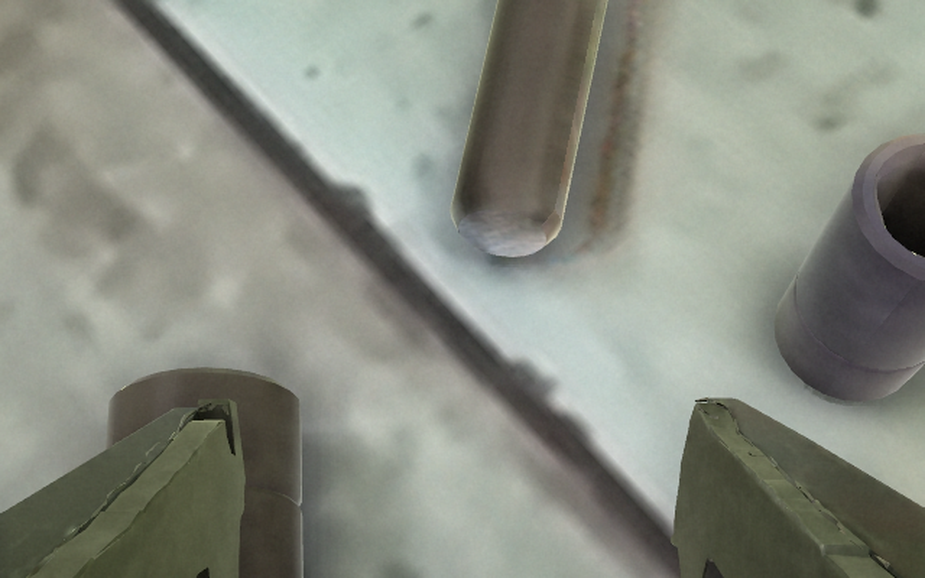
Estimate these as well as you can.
With depth held fixed, what translation aligns the gripper with the spot at pixel (528, 200)?
Answer:
0.009m to the right, 0.001m up
How far must the end effector move forward until its tips are level with the spot at pixel (286, 493)?
Answer:
0.018m
Right or left: which way to slide the gripper toward the spot at pixel (286, 493)?
Answer:
left
How far is the fingertip position from the spot at pixel (552, 178)?
Answer:
0.055m
find the forward offset of the spot at pixel (528, 200) from the fingertips along the tool axis
Answer:
0.049m
